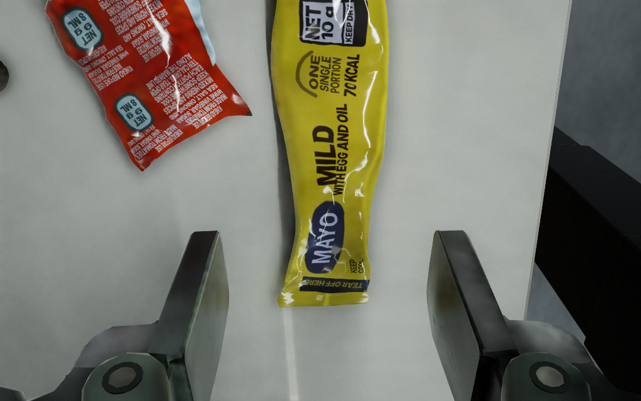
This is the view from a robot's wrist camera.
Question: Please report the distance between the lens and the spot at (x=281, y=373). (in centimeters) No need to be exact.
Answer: 19

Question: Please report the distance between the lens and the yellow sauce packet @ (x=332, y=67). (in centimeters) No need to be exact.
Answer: 13

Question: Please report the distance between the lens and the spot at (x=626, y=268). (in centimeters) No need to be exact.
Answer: 34

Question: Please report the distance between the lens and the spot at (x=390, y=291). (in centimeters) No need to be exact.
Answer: 17

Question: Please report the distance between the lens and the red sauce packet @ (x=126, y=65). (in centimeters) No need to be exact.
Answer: 13

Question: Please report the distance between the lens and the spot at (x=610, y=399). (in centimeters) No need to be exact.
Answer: 8

